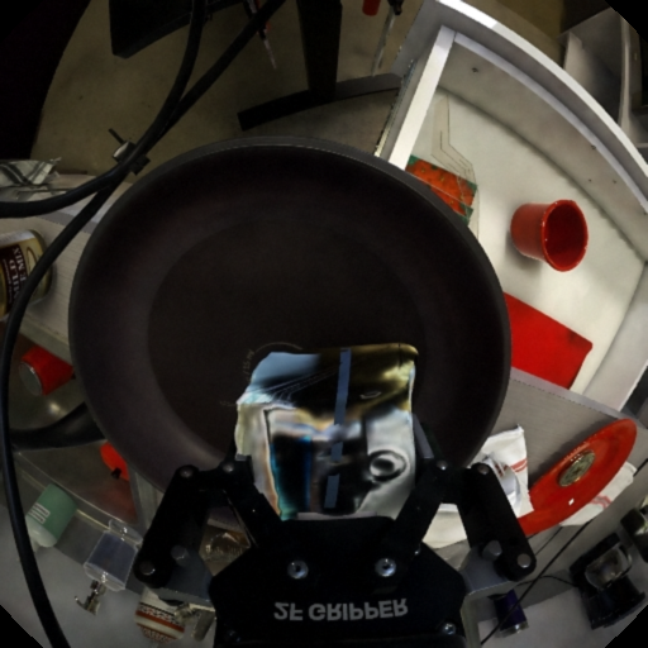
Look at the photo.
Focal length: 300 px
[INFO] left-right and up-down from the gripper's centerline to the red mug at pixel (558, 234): 335 millimeters right; 121 millimeters up
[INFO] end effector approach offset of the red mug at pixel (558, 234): 207 millimeters
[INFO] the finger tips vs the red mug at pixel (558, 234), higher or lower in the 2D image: lower
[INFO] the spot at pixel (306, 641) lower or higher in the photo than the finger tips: lower
